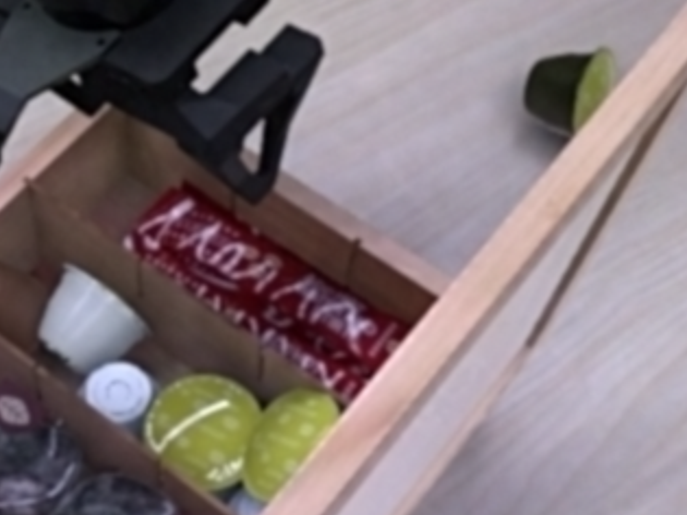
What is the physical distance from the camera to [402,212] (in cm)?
72.1

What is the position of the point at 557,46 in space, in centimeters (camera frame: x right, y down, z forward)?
(11.9, -11.9, 79.3)

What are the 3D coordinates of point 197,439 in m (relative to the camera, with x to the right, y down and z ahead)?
(-0.063, 0.079, 0.588)

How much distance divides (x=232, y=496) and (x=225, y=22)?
0.756 ft

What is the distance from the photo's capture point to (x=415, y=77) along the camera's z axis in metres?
0.77

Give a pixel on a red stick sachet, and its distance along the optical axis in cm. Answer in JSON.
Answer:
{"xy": [347, 308], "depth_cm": 63.2}

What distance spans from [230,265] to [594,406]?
187mm

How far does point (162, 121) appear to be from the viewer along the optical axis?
0.50 metres

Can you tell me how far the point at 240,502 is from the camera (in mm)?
585

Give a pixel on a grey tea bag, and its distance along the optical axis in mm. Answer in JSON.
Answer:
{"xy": [140, 511], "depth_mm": 556}

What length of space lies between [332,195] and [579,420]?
6.72 inches

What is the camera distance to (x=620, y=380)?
679 millimetres

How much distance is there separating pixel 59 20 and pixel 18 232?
167 mm

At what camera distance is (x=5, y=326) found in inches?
24.12

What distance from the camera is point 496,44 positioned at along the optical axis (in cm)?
79.0

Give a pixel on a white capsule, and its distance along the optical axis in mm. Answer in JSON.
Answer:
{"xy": [90, 334], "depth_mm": 613}

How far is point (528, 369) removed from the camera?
2.223ft
